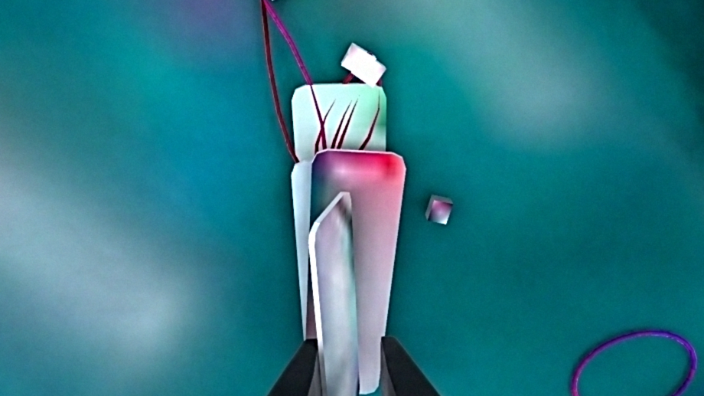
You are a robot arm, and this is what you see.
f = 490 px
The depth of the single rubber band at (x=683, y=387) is 13.9 centimetres.
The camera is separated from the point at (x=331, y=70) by 10.0 centimetres.
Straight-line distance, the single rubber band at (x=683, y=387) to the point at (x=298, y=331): 10.9 centimetres.
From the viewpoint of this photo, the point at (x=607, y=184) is 11.3 centimetres away.
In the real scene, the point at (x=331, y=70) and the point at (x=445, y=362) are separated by 8.4 centimetres, point to point.
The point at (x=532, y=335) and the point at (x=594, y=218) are 3.6 centimetres apart.
